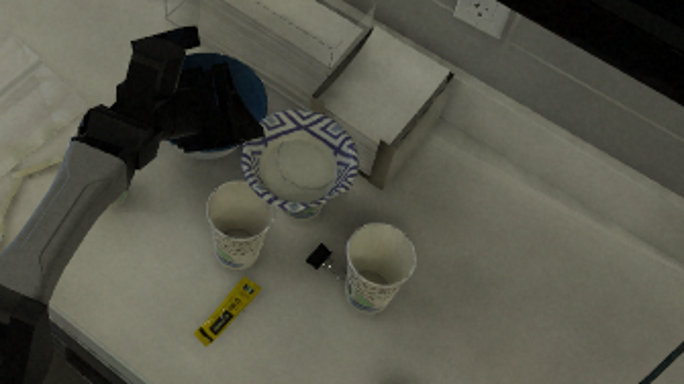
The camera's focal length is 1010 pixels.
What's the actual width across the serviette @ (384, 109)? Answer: 0.12 metres
